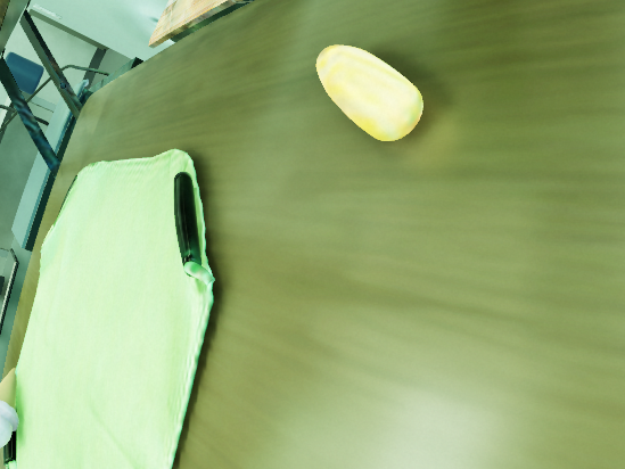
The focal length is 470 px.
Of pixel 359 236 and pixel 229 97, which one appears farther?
pixel 229 97

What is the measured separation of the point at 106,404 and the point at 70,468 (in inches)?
2.65

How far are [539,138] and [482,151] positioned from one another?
0.60 inches

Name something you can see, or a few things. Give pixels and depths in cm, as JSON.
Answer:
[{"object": "green cloth", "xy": [105, 451], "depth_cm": 19.6}]

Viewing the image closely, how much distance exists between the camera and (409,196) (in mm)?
121

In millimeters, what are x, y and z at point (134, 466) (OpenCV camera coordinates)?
(-74, 99, 172)

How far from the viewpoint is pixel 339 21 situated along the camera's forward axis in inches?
6.55

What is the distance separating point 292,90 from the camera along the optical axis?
0.17m

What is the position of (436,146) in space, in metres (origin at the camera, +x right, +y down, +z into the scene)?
(0.033, -0.023, 0.119)

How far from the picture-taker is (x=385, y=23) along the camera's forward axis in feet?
0.48

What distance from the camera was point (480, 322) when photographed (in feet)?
0.32

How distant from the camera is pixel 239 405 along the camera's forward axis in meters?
0.14

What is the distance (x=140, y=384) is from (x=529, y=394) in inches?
6.28

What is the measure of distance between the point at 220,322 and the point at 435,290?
3.36 inches

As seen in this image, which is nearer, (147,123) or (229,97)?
(229,97)

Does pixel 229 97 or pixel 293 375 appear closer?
pixel 293 375

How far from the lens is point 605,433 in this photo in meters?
0.07

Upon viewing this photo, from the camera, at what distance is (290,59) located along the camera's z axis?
182 millimetres
